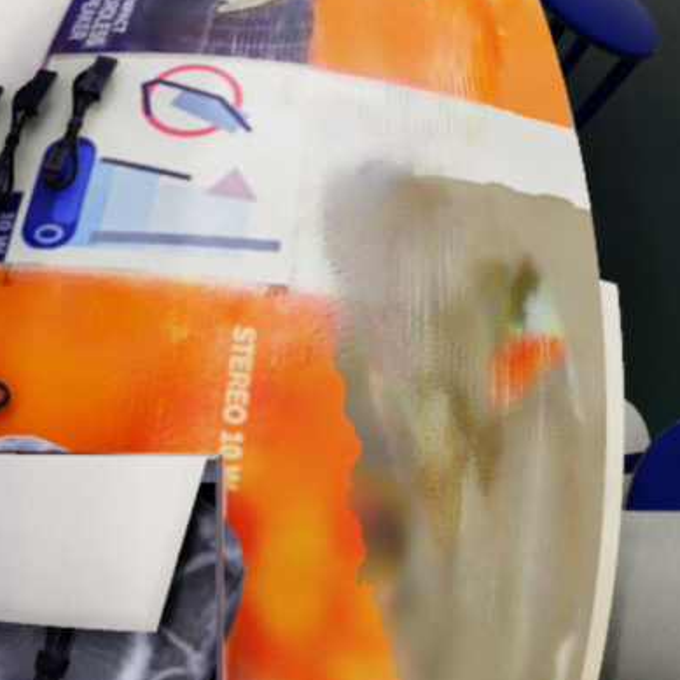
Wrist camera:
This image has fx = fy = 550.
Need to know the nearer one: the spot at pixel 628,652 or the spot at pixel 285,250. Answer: The spot at pixel 285,250.
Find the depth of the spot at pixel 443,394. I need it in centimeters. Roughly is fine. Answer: 25 cm.
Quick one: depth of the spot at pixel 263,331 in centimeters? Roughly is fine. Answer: 24 cm.
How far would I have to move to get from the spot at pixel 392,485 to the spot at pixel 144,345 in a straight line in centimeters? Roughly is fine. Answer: 13 cm.
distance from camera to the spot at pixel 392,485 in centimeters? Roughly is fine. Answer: 23 cm.
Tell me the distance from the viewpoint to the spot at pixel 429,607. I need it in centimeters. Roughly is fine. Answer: 22 cm.
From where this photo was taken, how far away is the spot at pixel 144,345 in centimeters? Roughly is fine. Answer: 23 cm.
